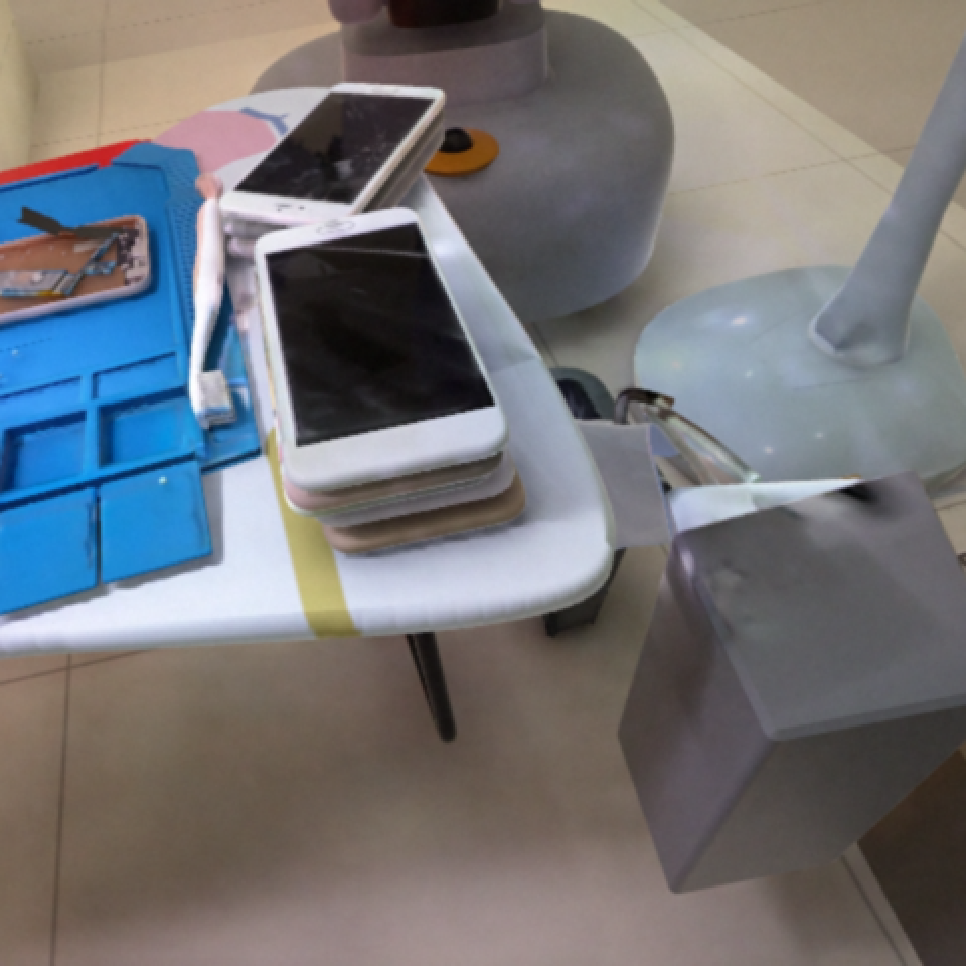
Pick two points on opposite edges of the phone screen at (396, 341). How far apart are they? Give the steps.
True size ~ 7.4 cm
Endpoints: (269, 367), (466, 327)
Size in pixels = sqrt((466 - 269)**2 + (367 - 327)**2) = 201 px
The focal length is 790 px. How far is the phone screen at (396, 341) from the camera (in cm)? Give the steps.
Distance from the camera = focal length * true size / size in pixels = 790 * 7.4 / 201 = 29.1 cm
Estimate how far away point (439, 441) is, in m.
0.255
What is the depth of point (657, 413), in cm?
43.0
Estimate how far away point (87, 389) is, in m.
0.360
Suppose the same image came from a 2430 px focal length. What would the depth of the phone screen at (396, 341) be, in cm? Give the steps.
Distance from the camera = focal length * true size / size in pixels = 2430 * 7.4 / 201 = 89.5 cm
